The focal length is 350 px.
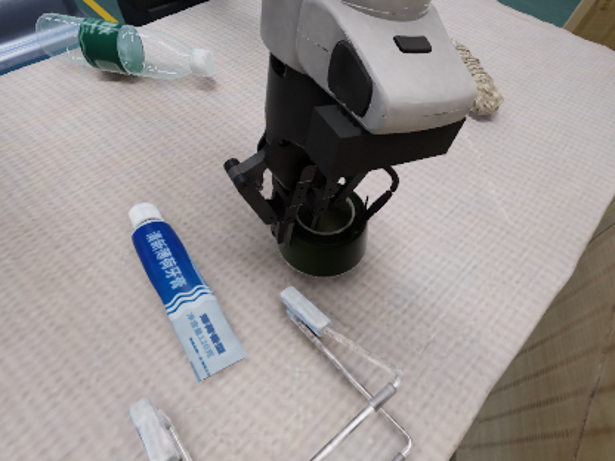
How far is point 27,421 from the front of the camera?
28.6cm

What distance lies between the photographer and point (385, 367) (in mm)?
211

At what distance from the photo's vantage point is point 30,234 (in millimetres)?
395

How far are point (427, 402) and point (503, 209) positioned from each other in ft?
0.86

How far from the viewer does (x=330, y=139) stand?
172mm

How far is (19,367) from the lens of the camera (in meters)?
0.31

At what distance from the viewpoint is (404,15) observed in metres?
0.17

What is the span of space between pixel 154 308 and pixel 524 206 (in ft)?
1.45

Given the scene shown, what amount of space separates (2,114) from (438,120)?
0.57 m

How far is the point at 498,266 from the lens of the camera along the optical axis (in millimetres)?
374

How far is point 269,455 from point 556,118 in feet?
2.00

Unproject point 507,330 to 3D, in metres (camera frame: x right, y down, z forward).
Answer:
(0.204, 0.102, 0.329)

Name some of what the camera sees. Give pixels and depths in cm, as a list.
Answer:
- clear plastic water bottle [136,43]: 51.5 cm
- silver metal folding stand [151,429]: 24.6 cm

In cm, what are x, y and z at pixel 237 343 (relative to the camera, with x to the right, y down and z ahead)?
(-6.2, 10.5, 32.0)

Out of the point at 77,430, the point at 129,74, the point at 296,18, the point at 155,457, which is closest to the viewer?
the point at 296,18

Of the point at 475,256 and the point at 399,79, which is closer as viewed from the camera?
the point at 399,79

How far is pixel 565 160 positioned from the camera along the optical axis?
0.48 m

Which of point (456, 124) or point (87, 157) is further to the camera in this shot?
point (87, 157)
